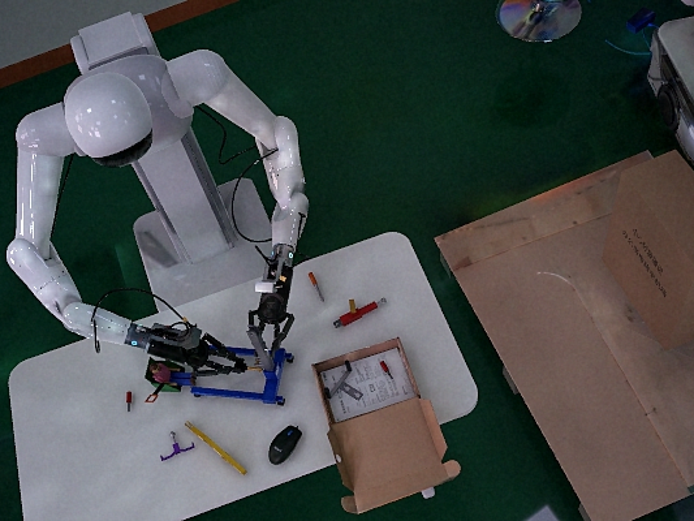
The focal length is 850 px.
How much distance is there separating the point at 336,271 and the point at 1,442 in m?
1.55

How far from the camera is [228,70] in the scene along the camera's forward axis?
2074 mm

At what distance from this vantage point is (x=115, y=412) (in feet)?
7.49

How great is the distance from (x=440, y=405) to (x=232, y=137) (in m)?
1.99

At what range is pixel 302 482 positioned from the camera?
9.460ft

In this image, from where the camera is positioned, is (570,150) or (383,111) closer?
(570,150)

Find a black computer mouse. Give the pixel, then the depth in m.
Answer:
(281, 450), 2.124 m

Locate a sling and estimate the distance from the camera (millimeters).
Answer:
[173,365], 2303 millimeters

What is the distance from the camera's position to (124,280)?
343.1cm

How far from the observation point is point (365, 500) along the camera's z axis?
80.92 inches

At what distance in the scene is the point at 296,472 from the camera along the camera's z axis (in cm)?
212.6

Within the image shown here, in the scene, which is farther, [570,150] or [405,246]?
[570,150]

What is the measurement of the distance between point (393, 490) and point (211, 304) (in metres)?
0.76

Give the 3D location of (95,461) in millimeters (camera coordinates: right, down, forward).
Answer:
(-655, 525, 2213)

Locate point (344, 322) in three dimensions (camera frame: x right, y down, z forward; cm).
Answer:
(-0.7, 16.9, 231.1)

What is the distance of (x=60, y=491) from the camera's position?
218.1cm

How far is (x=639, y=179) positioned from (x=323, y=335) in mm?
1096

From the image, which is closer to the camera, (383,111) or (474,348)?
(474,348)

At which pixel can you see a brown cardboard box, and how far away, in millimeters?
[367,452], 2094 millimeters

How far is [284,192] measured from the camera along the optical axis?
89.57 inches
